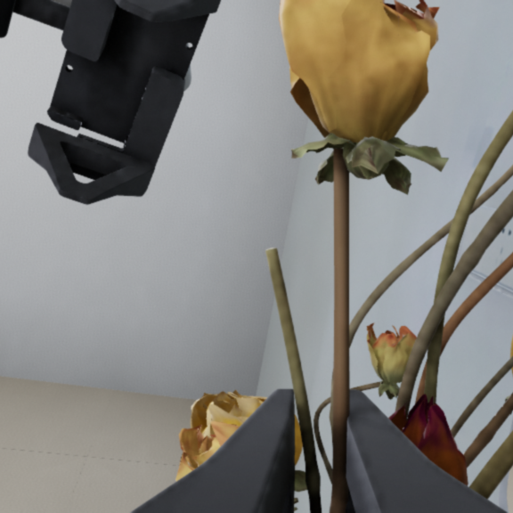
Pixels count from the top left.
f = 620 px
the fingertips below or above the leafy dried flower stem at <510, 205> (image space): below
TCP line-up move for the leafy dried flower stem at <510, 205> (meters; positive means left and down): (-0.034, -0.030)
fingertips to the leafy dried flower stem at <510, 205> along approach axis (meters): 0.020
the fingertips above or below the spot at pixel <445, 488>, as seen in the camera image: above
